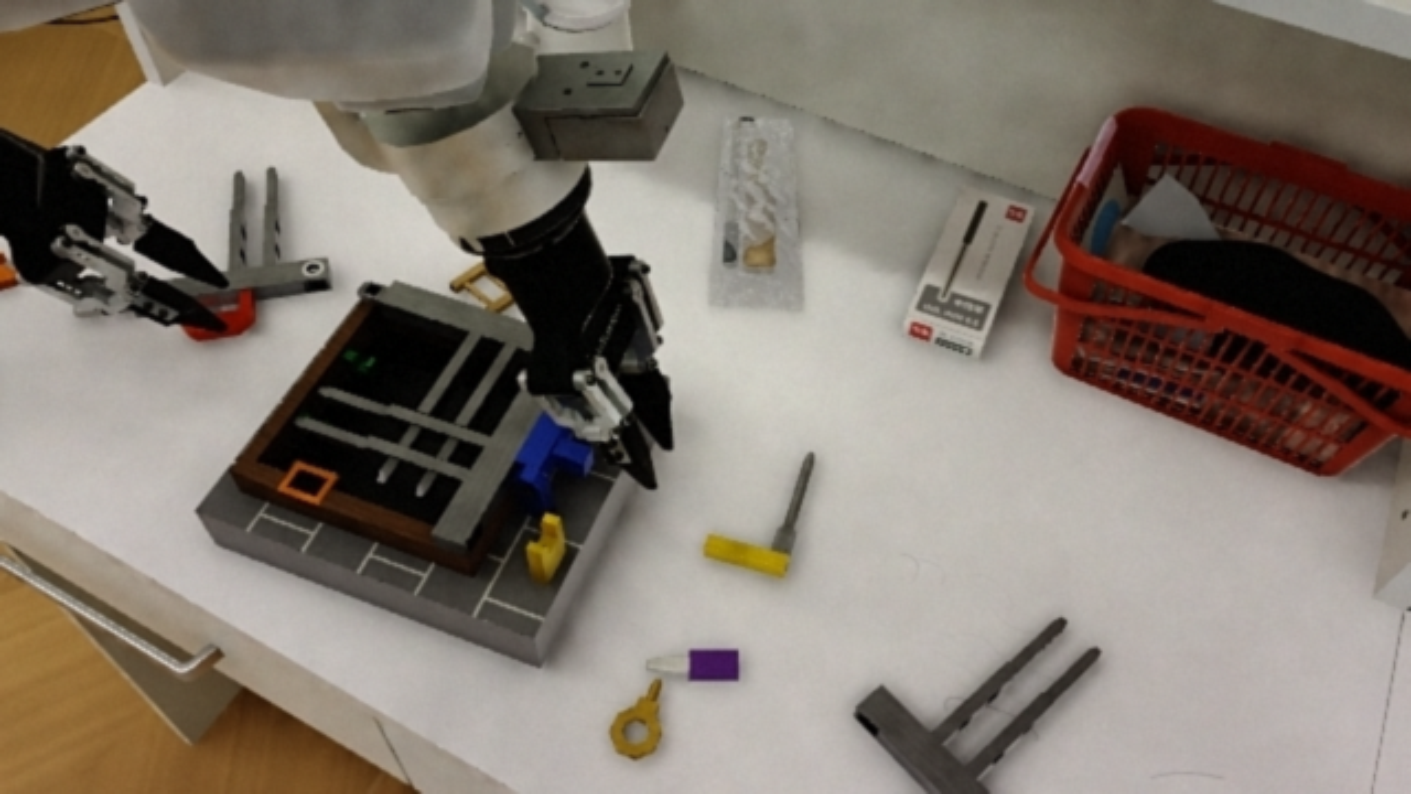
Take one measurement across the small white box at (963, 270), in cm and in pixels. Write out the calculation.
Physical size ≈ 5.5 cm
Opposite edges: (932, 258), (1006, 286)
Size in the image = √((1006 − 932)² + (286 − 258)²) = 79 px
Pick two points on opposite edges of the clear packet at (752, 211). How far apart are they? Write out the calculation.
Physical size ≈ 6.1 cm
Opposite edges: (716, 210), (797, 214)
Size in the image = √((797 − 716)² + (214 − 210)²) = 81 px
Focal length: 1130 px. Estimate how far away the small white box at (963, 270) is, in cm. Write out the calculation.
Depth = focal length × physical size ÷ size in the image = 1130 × 5.5 ÷ 79 = 78.7 cm
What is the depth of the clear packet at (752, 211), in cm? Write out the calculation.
Depth = focal length × physical size ÷ size in the image = 1130 × 6.1 ÷ 81 = 85.1 cm
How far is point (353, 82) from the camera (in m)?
0.290
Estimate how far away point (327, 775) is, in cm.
134.1
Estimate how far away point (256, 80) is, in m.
0.263
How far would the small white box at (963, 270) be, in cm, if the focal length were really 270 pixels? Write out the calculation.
Depth = focal length × physical size ÷ size in the image = 270 × 5.5 ÷ 79 = 18.8 cm
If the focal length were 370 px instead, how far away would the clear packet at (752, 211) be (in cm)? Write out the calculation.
Depth = focal length × physical size ÷ size in the image = 370 × 6.1 ÷ 81 = 27.9 cm
